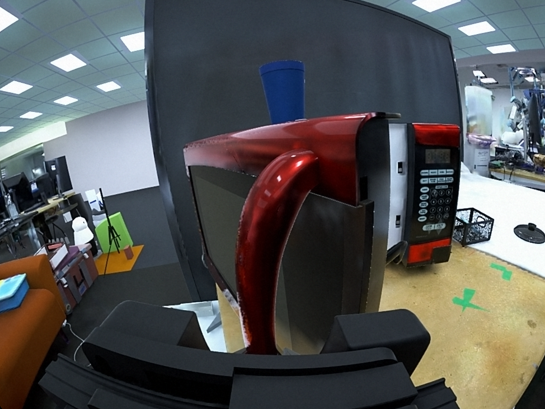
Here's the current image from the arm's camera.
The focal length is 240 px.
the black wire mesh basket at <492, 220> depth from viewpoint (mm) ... 415
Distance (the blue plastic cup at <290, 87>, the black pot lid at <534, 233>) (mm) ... 758
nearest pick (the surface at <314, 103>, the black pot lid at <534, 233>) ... black pot lid at <534, 233>
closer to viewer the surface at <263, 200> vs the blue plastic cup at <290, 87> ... surface at <263, 200>
